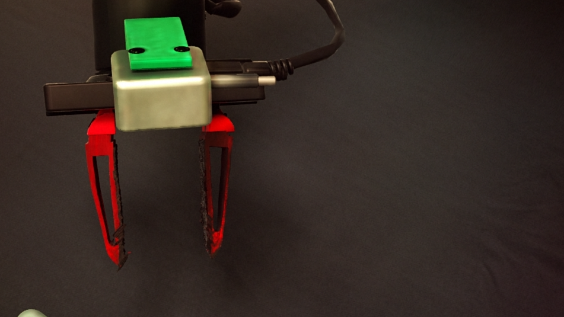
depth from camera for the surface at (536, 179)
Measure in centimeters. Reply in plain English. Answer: Seen from the camera, the surface at (536, 179) lies at a depth of 64.9 cm.
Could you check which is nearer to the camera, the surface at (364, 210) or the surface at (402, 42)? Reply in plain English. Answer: When the surface at (364, 210) and the surface at (402, 42) are compared by distance to the camera, the closer is the surface at (364, 210).
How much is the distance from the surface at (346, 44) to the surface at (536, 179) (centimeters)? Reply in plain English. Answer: The segment joining the surface at (346, 44) and the surface at (536, 179) has a length of 17.8 cm.
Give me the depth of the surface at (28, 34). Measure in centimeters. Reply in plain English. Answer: The depth of the surface at (28, 34) is 69.9 cm.
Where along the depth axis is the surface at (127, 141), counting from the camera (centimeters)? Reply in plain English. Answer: The surface at (127, 141) sits 64.0 cm from the camera.
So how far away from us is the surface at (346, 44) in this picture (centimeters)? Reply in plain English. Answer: The camera sees the surface at (346, 44) at a depth of 72.3 cm.
